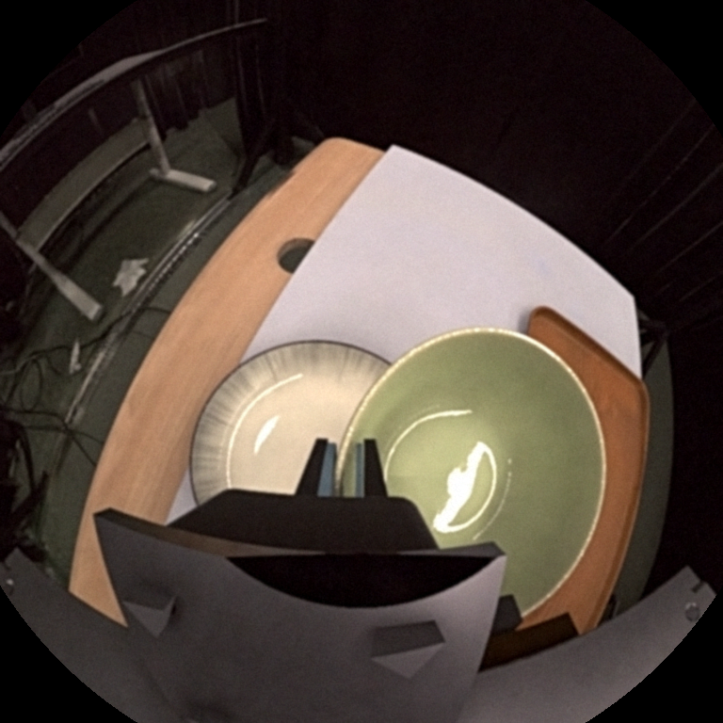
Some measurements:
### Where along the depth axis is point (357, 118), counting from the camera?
It's 1059 millimetres away.

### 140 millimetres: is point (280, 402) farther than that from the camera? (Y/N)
Y

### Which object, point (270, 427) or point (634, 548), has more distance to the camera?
Farther: point (634, 548)

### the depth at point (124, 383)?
The camera is 775 millimetres from point (124, 383).

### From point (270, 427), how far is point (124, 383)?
Best guess: 937 millimetres.

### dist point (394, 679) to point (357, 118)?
Approximately 1578 millimetres.

